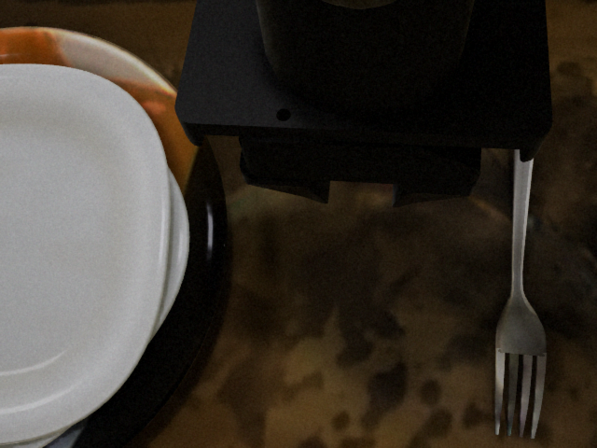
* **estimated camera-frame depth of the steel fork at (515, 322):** 324mm
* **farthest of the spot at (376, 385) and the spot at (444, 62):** The spot at (376, 385)
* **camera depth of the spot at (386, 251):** 351mm
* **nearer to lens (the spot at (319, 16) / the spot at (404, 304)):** The spot at (319, 16)
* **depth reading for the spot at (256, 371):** 343mm
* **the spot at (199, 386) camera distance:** 344mm
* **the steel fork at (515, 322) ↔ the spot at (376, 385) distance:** 78mm
